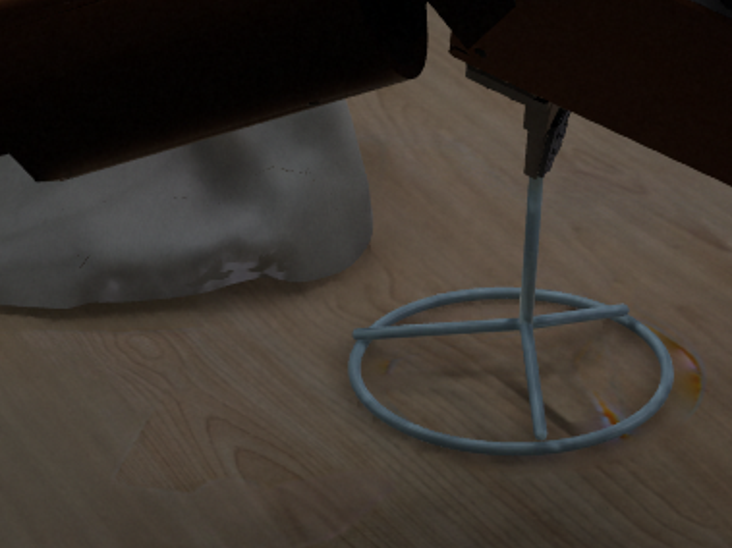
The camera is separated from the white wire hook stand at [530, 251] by 0.999 meters.
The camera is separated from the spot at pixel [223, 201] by 1.107 meters.
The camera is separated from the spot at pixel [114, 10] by 0.529 meters.
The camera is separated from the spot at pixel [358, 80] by 0.532 meters.
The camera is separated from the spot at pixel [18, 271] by 1.089 meters.
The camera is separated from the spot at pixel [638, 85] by 0.675 meters.
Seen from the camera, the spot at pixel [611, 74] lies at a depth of 0.676 meters.
